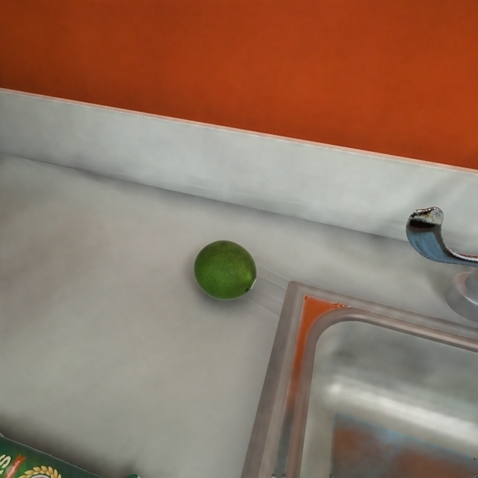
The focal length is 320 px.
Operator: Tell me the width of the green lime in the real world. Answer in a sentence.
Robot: The span of the green lime from edge to edge is 5.9 centimetres.
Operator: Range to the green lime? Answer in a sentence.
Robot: In this image, the depth of the green lime is roughly 28.5 centimetres.
